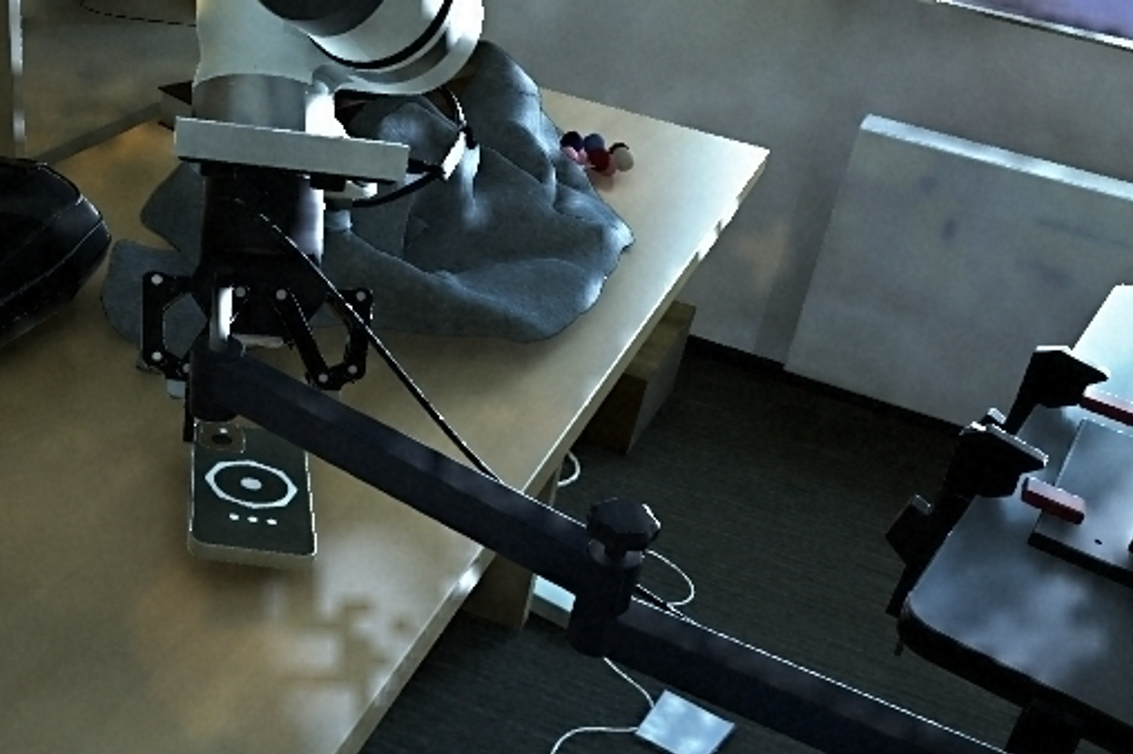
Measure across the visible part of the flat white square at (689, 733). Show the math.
Physical size ≈ 10.1 cm
Opposite edges: (649, 712), (718, 749)
Size in pixels = √((718 - 649)² + (749 - 712)²) = 78 px
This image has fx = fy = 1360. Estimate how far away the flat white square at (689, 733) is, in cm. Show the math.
Depth = focal length · physical size / size in pixels = 1360 · 10.1 / 78 = 176.1 cm
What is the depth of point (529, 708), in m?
1.802
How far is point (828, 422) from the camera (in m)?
2.570
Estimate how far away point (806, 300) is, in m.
2.464
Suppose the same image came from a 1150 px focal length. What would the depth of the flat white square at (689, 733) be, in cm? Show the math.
Depth = focal length · physical size / size in pixels = 1150 · 10.1 / 78 = 148.9 cm
